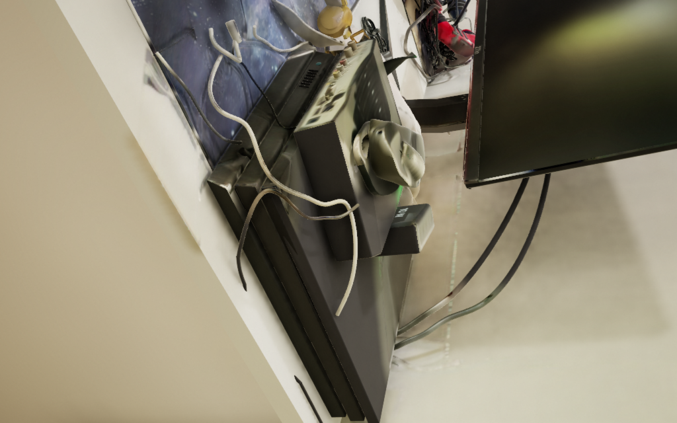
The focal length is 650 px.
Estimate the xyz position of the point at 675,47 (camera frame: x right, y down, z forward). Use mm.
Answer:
(420, -204, 810)

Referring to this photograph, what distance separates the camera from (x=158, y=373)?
2.269 feet

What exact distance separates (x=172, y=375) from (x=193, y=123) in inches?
11.13

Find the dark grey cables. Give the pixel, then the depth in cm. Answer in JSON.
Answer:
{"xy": [492, 242], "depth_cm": 80.5}

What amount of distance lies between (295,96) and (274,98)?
2.6 centimetres

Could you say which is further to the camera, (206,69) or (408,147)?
(408,147)

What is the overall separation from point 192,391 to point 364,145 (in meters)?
0.322

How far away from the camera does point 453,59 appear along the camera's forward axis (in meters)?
1.482

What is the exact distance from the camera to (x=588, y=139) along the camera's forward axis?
29.36 inches

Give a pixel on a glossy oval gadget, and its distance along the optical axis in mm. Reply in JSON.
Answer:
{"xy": [378, 158], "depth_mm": 630}

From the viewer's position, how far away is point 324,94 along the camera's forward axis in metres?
0.670

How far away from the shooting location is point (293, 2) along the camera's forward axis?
0.803m

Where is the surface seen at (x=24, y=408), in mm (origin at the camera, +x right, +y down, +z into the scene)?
(-389, 244, 804)

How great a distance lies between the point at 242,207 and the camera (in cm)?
58.1

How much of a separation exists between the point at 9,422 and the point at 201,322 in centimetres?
39.7

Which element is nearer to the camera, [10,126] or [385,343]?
[10,126]

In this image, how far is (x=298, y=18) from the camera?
29.64 inches

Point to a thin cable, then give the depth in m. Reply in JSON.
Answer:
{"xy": [346, 213], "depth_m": 0.607}

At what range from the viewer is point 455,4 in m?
1.539

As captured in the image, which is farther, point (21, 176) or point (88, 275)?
point (88, 275)
